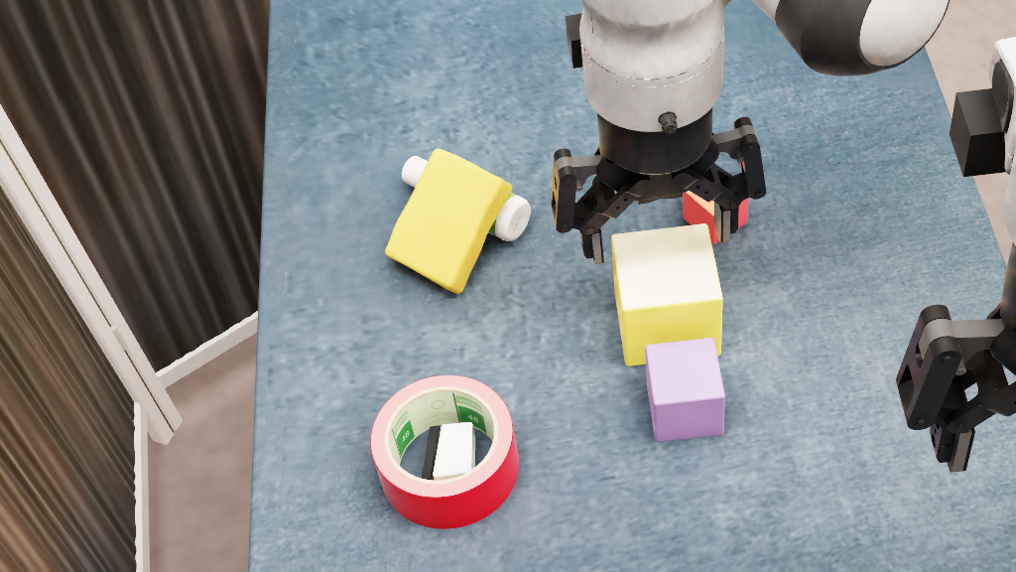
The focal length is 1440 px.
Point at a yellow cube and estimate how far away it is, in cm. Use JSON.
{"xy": [659, 287], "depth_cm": 104.2}
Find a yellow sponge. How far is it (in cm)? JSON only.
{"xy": [452, 241], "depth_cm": 113.0}
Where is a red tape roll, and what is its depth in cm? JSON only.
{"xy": [481, 493], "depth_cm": 99.6}
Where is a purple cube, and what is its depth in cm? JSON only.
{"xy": [694, 399], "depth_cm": 100.6}
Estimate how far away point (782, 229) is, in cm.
115.7
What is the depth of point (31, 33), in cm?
145.6
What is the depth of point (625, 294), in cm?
104.1
